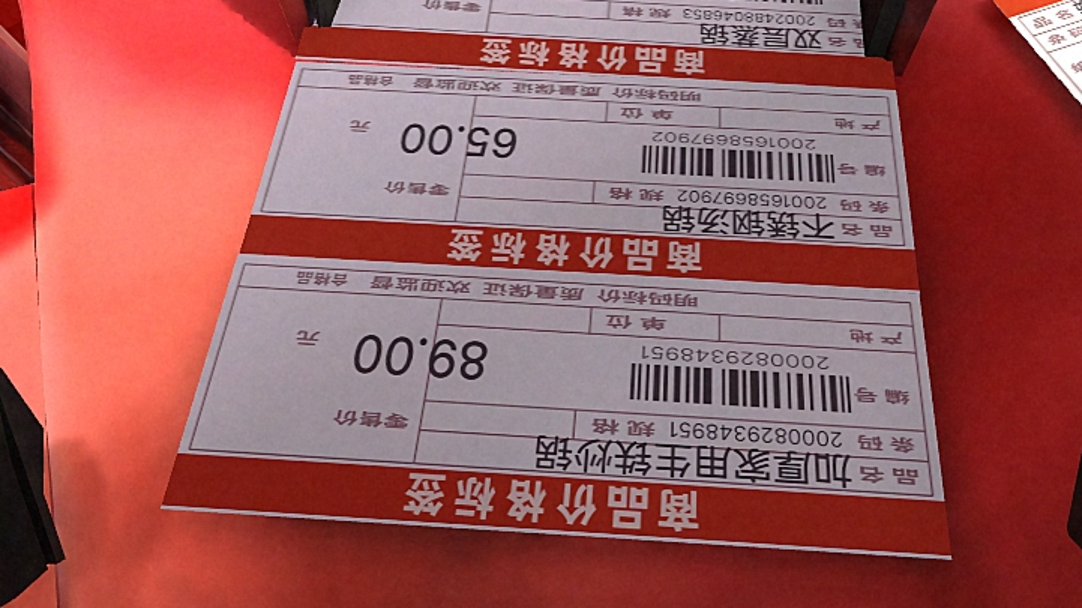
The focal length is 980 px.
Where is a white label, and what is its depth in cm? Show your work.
Pixel: (545, 367)
Opposite edges: (199, 379), (934, 426)
Size in the image = √((934 - 199)² + (426 - 379)²) = 737 px
Physical size ≈ 9.3 cm
Distance from the camera = focal length × physical size / size in the image = 980 × 9.3 / 737 = 12.4 cm
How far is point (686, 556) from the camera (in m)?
0.120
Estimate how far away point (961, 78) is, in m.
0.161
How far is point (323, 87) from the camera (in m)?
0.150
